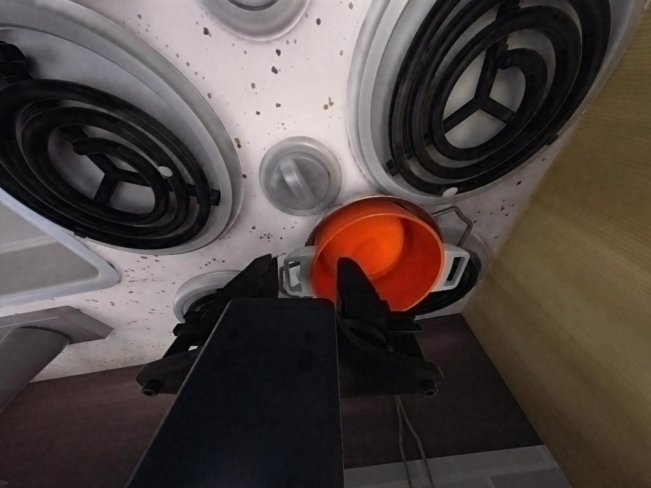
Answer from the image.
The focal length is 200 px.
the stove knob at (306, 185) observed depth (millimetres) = 122
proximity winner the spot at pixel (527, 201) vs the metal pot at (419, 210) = metal pot at (419, 210)
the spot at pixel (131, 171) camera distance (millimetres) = 116
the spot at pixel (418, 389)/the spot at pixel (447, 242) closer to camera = spot at pixel (418, 389)
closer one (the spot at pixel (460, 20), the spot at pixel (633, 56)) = spot at pixel (460, 20)
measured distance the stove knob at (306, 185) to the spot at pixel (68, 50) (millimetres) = 110
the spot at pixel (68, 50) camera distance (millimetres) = 83
